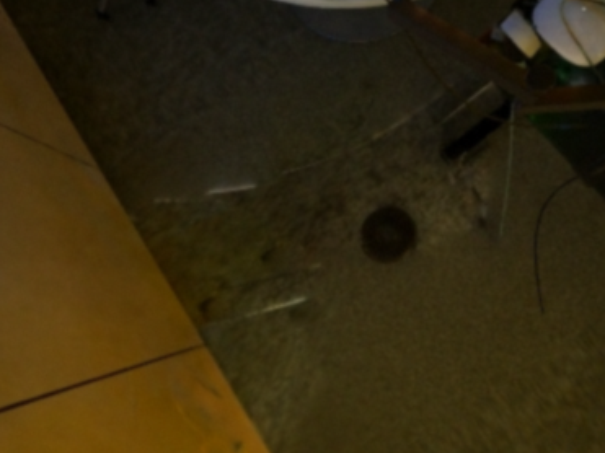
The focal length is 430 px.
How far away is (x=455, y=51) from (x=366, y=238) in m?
1.175

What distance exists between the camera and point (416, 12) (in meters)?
0.594

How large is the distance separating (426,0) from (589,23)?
1232 millimetres

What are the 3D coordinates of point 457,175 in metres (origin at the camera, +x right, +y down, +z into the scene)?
(0.604, -0.200, 1.639)

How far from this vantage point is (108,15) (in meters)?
2.033

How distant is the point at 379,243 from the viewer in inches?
67.26

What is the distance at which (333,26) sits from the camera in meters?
1.875

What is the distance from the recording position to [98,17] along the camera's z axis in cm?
199.5

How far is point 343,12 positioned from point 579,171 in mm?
1327

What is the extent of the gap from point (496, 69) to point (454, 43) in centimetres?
6.7

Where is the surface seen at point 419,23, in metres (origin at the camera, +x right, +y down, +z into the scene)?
(0.165, -0.282, 0.591)

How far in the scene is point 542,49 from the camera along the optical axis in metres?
0.923

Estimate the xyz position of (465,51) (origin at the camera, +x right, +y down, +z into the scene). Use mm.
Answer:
(222, -238, 573)

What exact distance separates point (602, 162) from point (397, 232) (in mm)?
891

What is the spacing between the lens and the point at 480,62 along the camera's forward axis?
568 millimetres

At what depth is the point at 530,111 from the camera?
0.589 meters

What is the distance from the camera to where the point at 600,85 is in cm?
56.1
